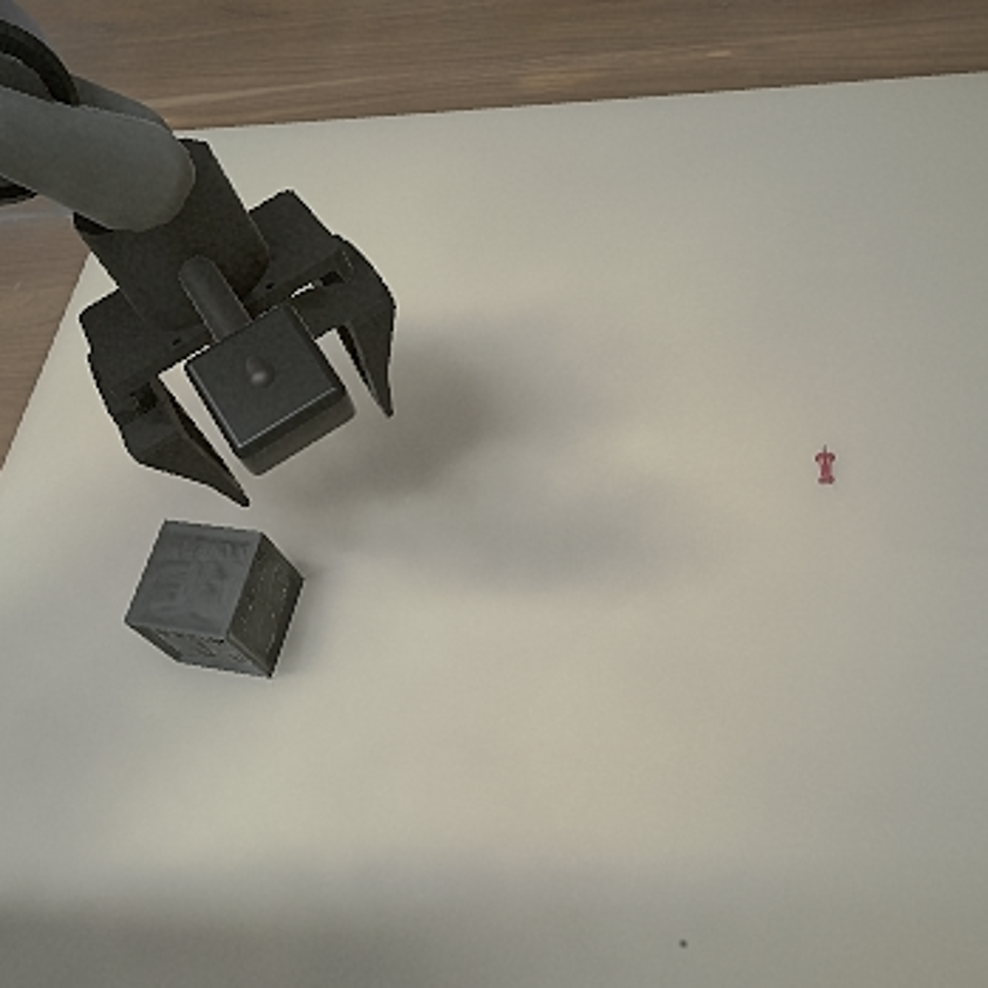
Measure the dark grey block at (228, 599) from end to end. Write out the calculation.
Physical size: about 7.4 cm
Opposite edges: (145, 572), (291, 620)
Size in the image = sqrt((291 - 145)^2 + (620 - 572)^2) = 154 px
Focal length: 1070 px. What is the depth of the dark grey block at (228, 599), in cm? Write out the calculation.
Distance = focal length * physical size / size in the image = 1070 * 7.4 / 154 = 51.4 cm
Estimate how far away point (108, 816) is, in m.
0.50
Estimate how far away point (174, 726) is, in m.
0.52
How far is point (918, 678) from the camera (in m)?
0.45
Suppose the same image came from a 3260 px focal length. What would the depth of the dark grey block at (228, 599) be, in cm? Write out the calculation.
Distance = focal length * physical size / size in the image = 3260 * 7.4 / 154 = 156.6 cm
